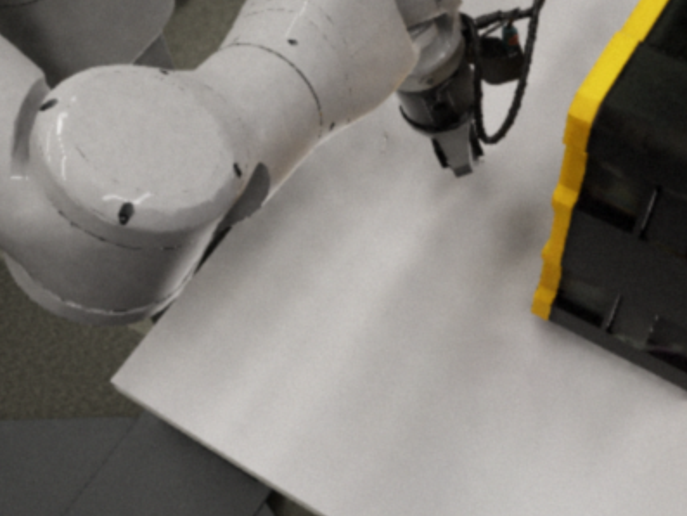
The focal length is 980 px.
Camera distance of point <471, 442>, in centimetres? Roughly is fine. Format: JSON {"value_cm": 82}
Camera distance of point <296, 378>, in centimetres? Roughly is fine. Format: JSON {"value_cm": 86}
Camera distance of point <239, 142>, in centimetres? Roughly is fine. Format: JSON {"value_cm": 50}
Camera distance of point <250, 272>, in centimetres? Roughly is fine. Format: JSON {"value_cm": 92}
